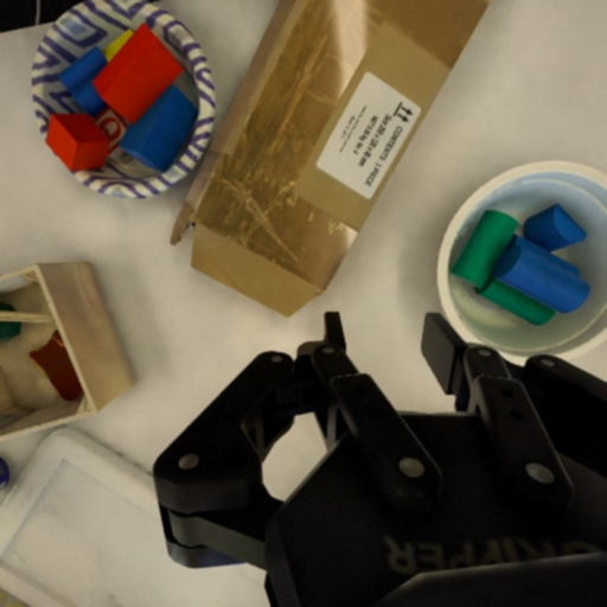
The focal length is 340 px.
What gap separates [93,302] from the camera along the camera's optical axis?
1.058 ft

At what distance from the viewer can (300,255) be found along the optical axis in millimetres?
275

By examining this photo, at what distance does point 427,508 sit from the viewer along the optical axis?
0.066 meters

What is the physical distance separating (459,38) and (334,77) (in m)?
0.096

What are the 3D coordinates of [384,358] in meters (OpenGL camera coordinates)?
(0.080, -0.054, -0.337)

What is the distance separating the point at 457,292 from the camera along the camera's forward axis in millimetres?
318

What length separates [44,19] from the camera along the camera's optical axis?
3.269ft

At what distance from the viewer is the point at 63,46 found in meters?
0.275

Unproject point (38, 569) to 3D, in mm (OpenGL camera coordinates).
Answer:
(-295, -296, -381)

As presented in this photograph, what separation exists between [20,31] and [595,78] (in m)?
0.504

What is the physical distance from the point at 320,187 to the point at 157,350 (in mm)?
226

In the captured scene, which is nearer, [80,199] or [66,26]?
[66,26]

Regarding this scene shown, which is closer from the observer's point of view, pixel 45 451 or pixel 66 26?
pixel 66 26

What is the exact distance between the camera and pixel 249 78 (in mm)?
261

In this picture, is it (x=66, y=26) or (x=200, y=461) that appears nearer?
(x=200, y=461)

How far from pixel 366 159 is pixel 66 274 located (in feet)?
0.891

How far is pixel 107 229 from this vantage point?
0.329m

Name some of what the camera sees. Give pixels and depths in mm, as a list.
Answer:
- brown cardboard box (264,173): 259 mm
- green cylinder (477,253): 283 mm
- blue cylindrical block (550,276): 257 mm
- long red block (134,84): 257 mm
- red cube (85,152): 271 mm
- long blue block (160,148): 279 mm
